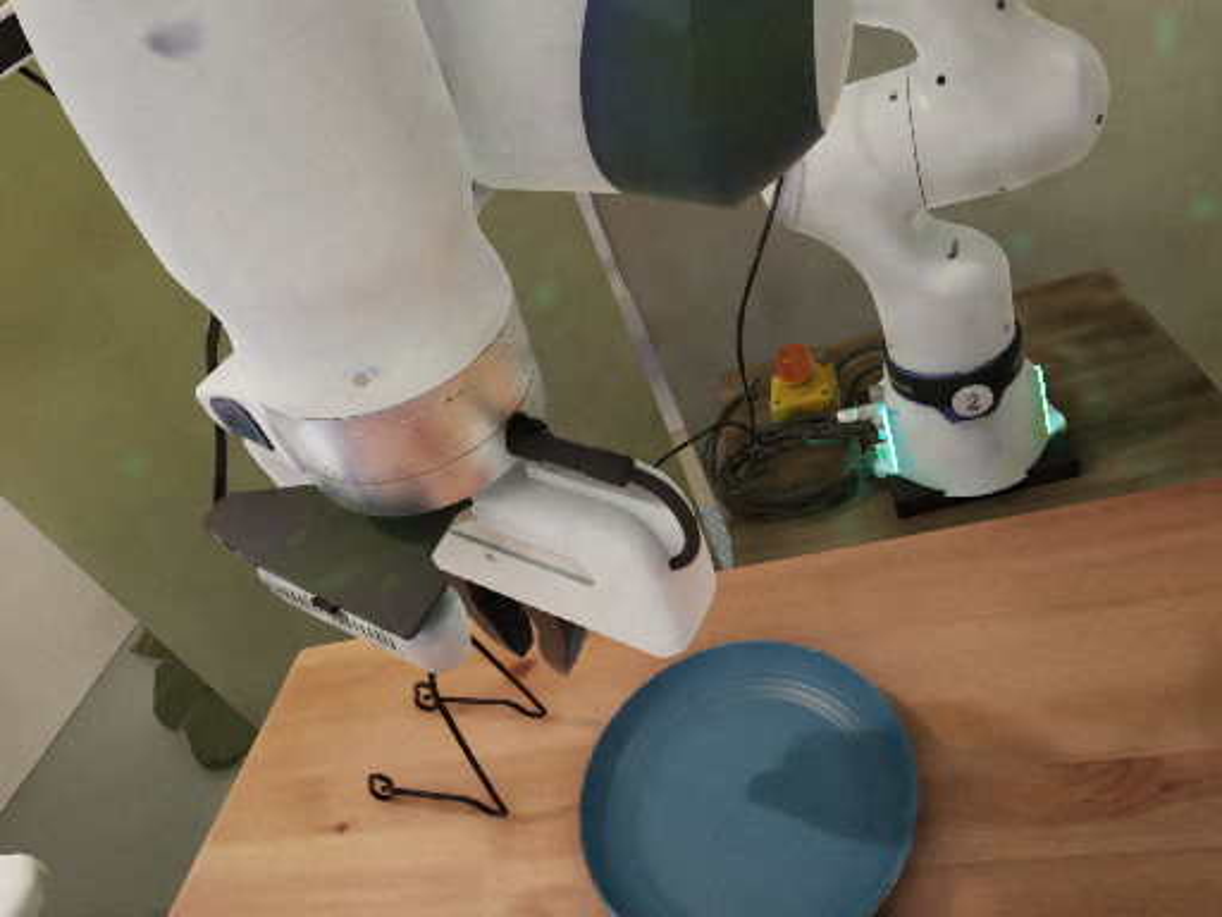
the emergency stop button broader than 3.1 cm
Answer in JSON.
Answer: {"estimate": true}
